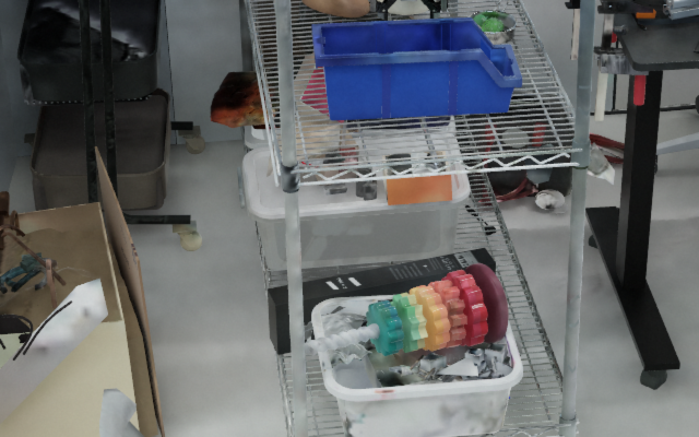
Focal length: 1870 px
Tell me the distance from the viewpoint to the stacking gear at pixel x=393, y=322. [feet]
11.2 ft

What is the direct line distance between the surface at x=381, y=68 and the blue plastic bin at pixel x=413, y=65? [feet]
0.2 ft

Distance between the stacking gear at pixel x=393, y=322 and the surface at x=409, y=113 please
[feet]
1.3 ft

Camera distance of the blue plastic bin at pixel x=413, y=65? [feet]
10.6 ft

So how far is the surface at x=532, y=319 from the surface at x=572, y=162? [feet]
2.8 ft

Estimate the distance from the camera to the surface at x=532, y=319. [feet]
13.2 ft

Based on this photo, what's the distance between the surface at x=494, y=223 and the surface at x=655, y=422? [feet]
2.7 ft

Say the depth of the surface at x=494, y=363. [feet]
11.3 ft

